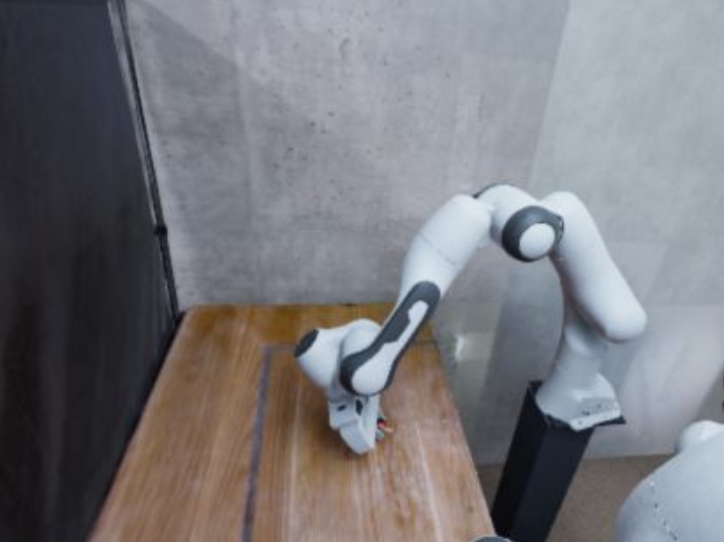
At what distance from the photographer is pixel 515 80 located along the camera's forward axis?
124.1 cm

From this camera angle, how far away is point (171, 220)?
1428mm

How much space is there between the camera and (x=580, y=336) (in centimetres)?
101.9

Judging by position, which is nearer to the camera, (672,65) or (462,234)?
(462,234)

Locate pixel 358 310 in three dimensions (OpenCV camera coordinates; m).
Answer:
(0.010, 0.136, 1.526)

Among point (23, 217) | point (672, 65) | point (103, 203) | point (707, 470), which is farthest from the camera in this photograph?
point (672, 65)

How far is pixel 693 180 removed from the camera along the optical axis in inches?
53.98

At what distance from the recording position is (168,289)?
4.819 feet

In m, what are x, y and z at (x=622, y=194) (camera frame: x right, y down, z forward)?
(0.852, -0.244, 1.393)

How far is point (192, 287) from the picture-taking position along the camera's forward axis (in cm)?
153.3

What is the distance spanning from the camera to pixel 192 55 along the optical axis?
1.228 meters

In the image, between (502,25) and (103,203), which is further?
(502,25)

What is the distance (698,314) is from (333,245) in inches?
56.15

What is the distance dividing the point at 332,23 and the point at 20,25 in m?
0.625

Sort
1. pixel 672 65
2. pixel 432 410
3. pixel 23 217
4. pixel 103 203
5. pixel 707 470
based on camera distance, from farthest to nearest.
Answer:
pixel 672 65
pixel 432 410
pixel 103 203
pixel 23 217
pixel 707 470

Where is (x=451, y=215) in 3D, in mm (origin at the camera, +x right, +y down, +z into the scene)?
(171, -96, 817)

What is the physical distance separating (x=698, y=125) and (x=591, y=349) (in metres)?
0.841

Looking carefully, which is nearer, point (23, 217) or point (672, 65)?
point (23, 217)

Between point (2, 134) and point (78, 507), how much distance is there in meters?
0.621

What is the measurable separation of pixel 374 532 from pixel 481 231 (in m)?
0.607

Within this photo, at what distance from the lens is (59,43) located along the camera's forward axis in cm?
92.3

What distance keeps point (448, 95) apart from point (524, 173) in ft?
1.070

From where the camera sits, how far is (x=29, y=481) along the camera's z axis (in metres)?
0.745
